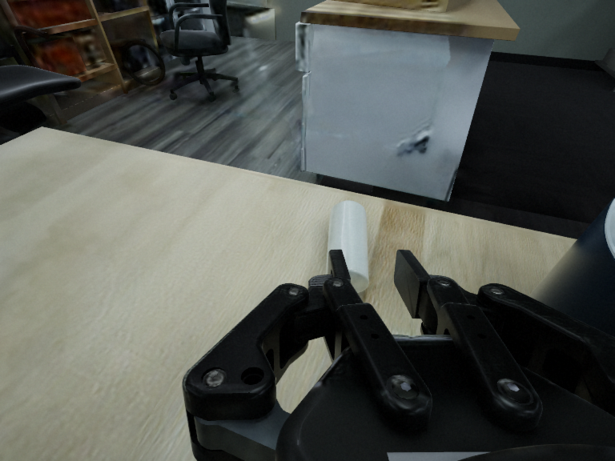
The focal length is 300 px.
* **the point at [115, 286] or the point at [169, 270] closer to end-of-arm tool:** the point at [169, 270]
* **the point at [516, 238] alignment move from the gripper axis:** right by 165mm, then down by 27mm
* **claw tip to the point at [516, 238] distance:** 198mm
